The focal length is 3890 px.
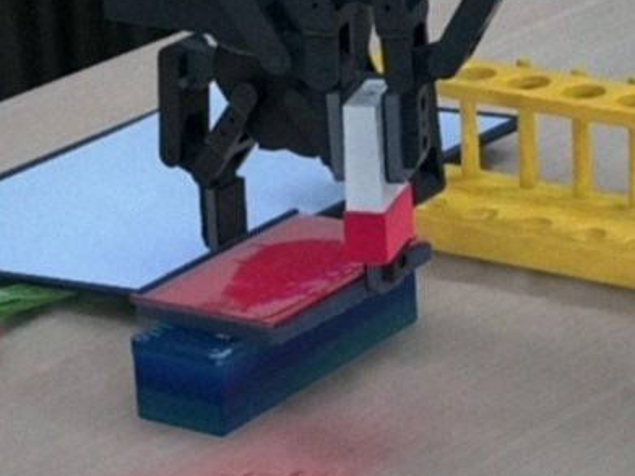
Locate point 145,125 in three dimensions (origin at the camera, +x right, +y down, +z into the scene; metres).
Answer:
(-0.094, -0.061, 2.124)

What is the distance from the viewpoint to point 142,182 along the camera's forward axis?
201.9 cm

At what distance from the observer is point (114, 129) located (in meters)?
2.13

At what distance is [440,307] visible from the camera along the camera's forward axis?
6.094ft

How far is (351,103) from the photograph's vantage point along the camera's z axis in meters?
1.50

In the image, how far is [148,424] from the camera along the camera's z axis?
1741mm

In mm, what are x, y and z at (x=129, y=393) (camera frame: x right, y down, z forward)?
(-86, 71, 1777)

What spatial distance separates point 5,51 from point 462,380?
0.91m

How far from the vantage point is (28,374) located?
1.81 meters

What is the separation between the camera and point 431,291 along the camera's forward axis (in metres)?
1.88

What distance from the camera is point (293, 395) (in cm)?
176.4

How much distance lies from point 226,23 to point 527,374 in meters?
0.23

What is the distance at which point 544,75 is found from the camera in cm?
189.5

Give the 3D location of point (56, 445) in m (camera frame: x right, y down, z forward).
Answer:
(-0.116, 0.092, 1.724)
